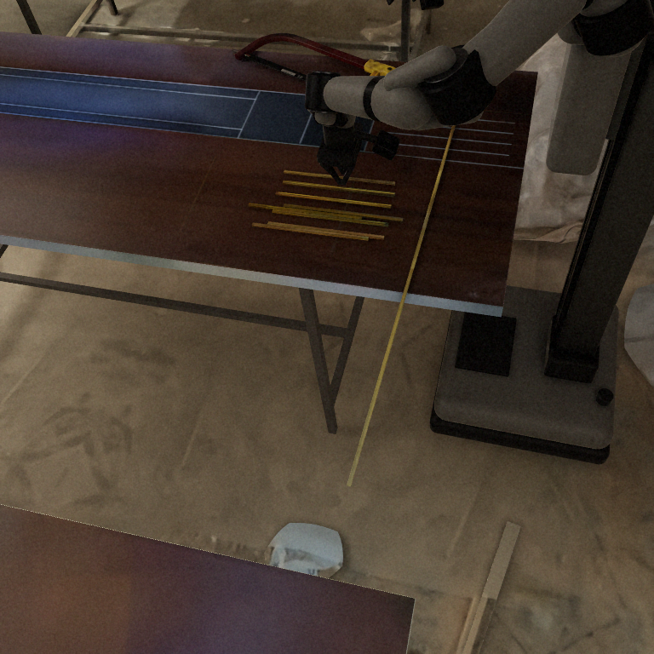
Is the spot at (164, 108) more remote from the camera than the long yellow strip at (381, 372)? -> yes
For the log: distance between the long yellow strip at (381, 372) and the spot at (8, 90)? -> About 1.26 metres.
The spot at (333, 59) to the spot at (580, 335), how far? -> Looks like 0.93 metres.
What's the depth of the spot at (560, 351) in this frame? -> Its depth is about 1.86 metres.
